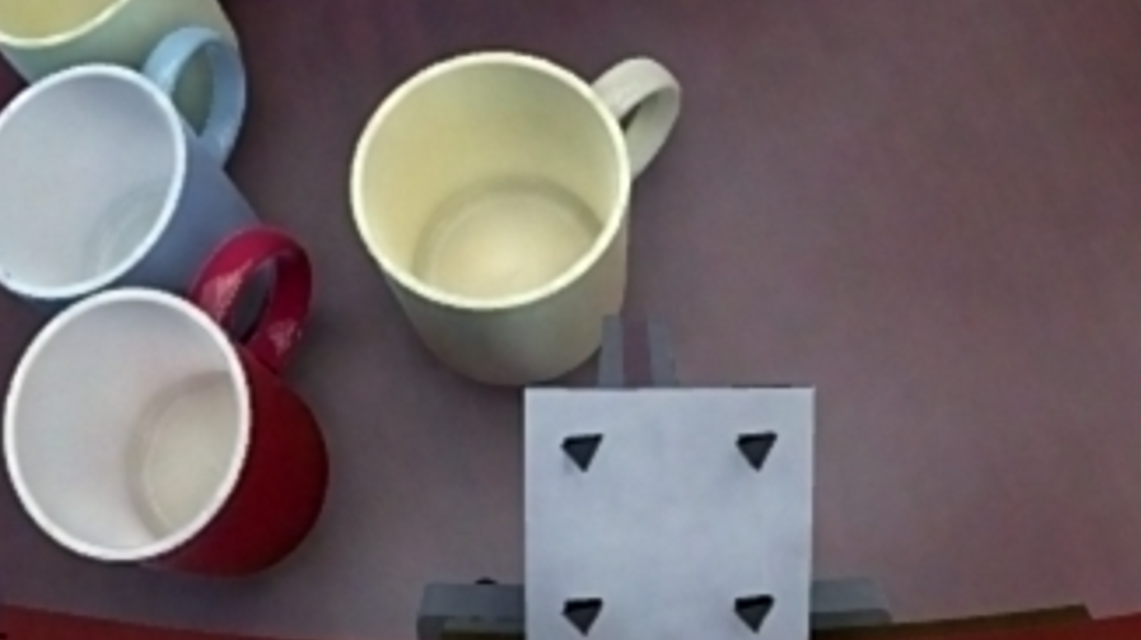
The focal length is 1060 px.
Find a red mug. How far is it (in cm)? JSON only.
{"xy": [229, 484], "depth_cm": 26.7}
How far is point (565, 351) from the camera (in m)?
0.348
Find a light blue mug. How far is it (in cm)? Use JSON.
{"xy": [40, 208], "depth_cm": 34.5}
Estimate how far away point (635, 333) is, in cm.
20.5
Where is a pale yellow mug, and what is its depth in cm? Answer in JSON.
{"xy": [512, 222], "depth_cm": 39.3}
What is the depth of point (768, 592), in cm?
9.4
